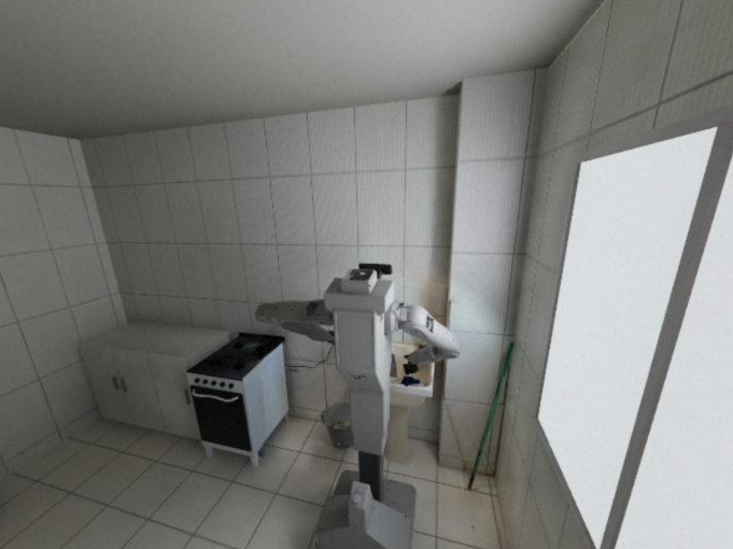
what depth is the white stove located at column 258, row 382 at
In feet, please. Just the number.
7.1
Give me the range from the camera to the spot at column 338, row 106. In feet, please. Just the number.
6.3
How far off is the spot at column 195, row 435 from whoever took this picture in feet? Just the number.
7.9
